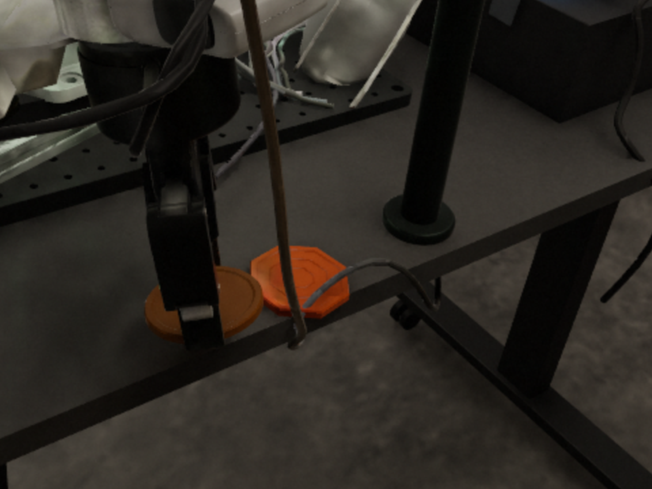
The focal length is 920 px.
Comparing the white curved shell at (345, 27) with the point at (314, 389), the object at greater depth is the point at (314, 389).
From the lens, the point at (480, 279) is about 202.3 cm away.
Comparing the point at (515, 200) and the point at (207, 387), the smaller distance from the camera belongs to the point at (515, 200).
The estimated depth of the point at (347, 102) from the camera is 76.5 cm.
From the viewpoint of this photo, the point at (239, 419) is 161.5 cm away.
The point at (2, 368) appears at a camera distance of 51.1 cm.
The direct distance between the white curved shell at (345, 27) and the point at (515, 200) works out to 20.2 cm.
